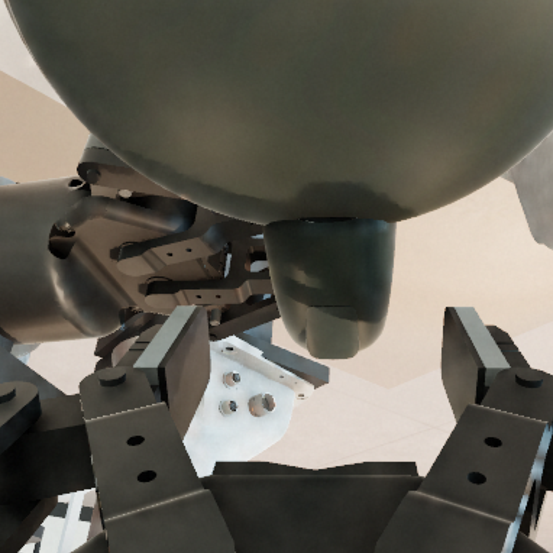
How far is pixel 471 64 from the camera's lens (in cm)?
9.6

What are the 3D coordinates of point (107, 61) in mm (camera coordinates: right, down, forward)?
(-28, -37, 105)

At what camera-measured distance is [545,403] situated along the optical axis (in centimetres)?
9.9

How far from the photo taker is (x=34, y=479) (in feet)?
0.365

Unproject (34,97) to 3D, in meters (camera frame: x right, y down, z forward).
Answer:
(-0.519, -0.387, 1.344)

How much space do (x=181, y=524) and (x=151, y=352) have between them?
65 millimetres

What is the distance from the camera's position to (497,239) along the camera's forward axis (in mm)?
1628

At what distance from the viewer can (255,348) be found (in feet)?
2.008

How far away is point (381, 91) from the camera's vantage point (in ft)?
0.326

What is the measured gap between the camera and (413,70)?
0.096 meters

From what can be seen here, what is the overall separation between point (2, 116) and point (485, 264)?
4.352 feet

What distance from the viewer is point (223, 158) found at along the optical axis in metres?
0.118

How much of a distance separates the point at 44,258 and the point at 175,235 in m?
0.053

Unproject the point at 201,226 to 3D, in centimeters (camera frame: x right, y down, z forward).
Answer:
(-2.9, -2.0, 24.0)

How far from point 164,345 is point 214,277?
0.141 metres

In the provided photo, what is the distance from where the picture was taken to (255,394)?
624mm
